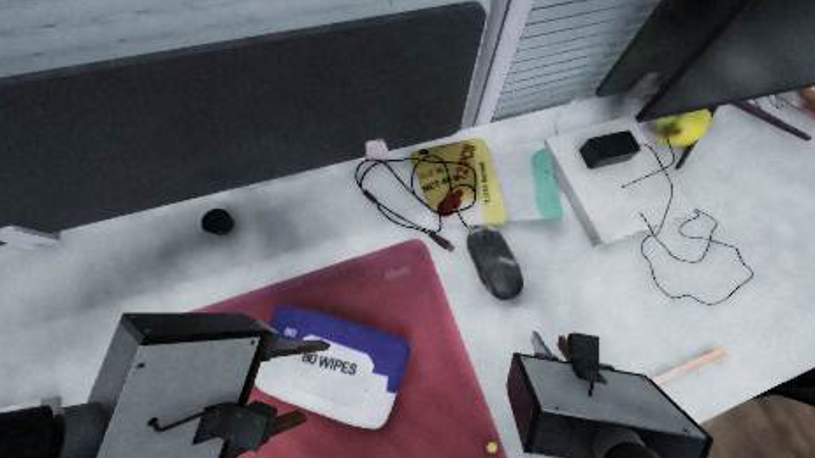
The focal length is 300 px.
grip width for the dark grey computer mouse located at (x=492, y=271)	0.066 m
nearer item, the dark grey computer mouse located at (x=492, y=271) vs the snack bag	The dark grey computer mouse
longest extent of the dark grey computer mouse located at (x=492, y=271)	0.131 m
